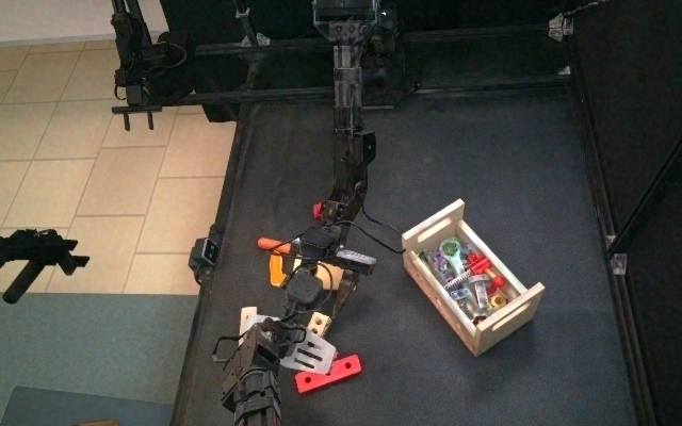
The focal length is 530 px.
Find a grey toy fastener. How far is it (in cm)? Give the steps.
Position in the image: (473, 281)
Opposite edges: (478, 274), (478, 304)
Apparent size = 304 - 274 = 30 px
Real size ≈ 4.9 cm
Distance from the camera = focal length * real size / apparent size = 530 * 4.9 / 30 = 86.6 cm
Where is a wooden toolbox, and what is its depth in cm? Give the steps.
Position in the image: (441, 222)
Opposite edges: (427, 218), (515, 329)
Apparent size = sqrt((515 - 427)^2 + (329 - 218)^2) = 142 px
Real size ≈ 23.2 cm
Distance from the camera = focal length * real size / apparent size = 530 * 23.2 / 142 = 86.6 cm
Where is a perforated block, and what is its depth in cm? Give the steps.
Position in the image: (337, 365)
Opposite edges: (297, 384), (357, 363)
Apparent size = sqrt((357 - 297)^2 + (384 - 363)^2) = 64 px
Real size ≈ 10.8 cm
Distance from the camera = focal length * real size / apparent size = 530 * 10.8 / 64 = 89.4 cm
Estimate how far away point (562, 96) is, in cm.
114.1
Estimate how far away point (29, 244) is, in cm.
90.1
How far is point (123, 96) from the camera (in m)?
2.468
